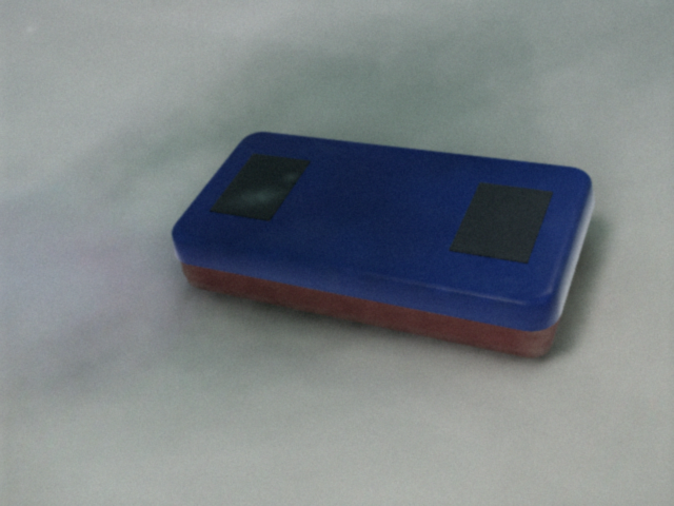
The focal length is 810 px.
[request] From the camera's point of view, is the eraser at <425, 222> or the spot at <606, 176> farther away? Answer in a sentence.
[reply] The spot at <606, 176> is the farther one.
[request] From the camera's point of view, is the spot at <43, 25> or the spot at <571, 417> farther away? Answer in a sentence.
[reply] The spot at <43, 25> is the farther one.
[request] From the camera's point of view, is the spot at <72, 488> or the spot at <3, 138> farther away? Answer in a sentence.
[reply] The spot at <3, 138> is the farther one.
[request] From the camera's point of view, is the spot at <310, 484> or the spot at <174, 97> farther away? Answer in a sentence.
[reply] The spot at <174, 97> is the farther one.
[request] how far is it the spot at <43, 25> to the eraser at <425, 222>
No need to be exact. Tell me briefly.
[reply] approx 28 centimeters
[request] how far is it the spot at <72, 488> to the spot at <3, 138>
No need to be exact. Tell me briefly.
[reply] Around 18 centimeters.
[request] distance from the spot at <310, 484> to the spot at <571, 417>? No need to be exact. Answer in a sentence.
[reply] That's roughly 6 centimeters.
